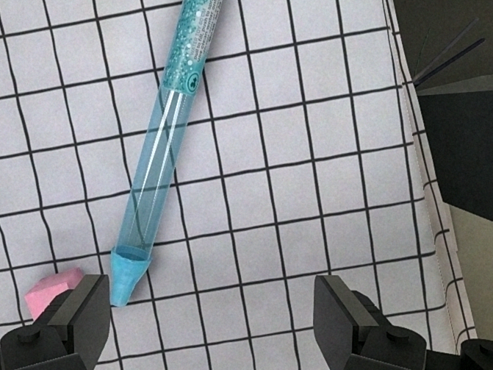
what's the side-to-side gap from the fingers to point (483,138)
Tell me briefly.
Answer:
Something like 27.9 cm right.
From the jaws, how far left or right is point (470,157)? Tell me briefly.
Answer:
My estimate is 28.5 cm right.
I want to know the distance between the gripper fingertips and point (114,267). Tell me briefly.
Answer:
My estimate: 21.5 cm.
Before grasping, in my camera's picture, do I need to go up or down to point straight at point (470,157)? Tell me briefly.
Answer:
Up, toward point (470,157).
What forward advance puts the fingertips level with point (470,157)? Tell me briefly.
Answer:
33.5 cm.
